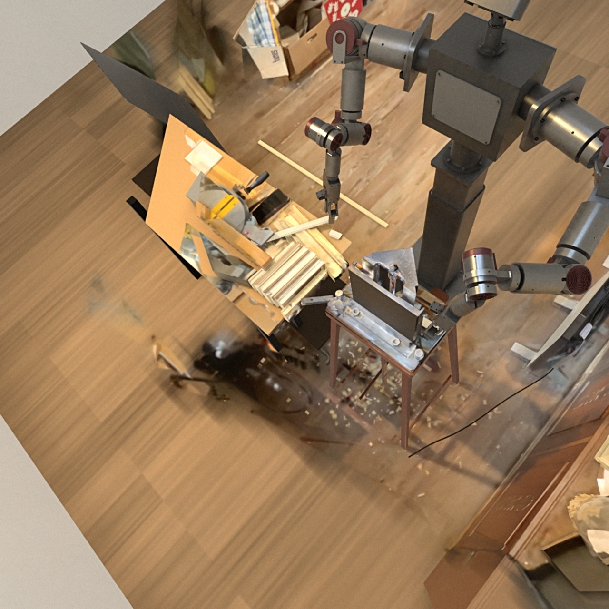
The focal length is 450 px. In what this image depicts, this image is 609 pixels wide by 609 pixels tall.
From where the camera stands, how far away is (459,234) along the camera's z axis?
6.116 feet

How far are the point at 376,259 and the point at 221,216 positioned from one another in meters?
0.811

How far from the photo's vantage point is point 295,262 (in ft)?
5.253

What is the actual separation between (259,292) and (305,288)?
0.625ft

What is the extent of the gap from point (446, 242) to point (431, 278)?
397mm

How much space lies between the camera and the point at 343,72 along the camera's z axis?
1484 millimetres

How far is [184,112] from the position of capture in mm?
2555

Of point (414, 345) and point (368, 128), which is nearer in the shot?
point (414, 345)

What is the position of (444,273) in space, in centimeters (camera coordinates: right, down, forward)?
(67.3, -15.0, 215.6)

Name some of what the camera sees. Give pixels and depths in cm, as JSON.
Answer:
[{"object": "grey miter saw", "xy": [207, 192], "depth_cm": 180.7}, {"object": "pale grey rectangular panel", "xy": [559, 350], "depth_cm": 179.9}, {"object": "black rounded slab", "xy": [262, 217], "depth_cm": 178.8}, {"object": "cardboard box", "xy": [299, 55], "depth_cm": 308.0}, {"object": "light wood strip", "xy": [312, 225], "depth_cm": 170.2}]

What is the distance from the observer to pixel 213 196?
1792mm

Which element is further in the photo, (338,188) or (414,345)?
(338,188)

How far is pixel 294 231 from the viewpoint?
67.25 inches

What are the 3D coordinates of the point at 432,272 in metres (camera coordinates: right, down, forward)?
(0.638, -0.158, 2.236)

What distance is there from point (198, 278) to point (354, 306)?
4.974 feet

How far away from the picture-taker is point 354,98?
1509mm

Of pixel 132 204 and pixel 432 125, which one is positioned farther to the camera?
pixel 132 204

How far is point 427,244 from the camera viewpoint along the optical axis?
2051 millimetres
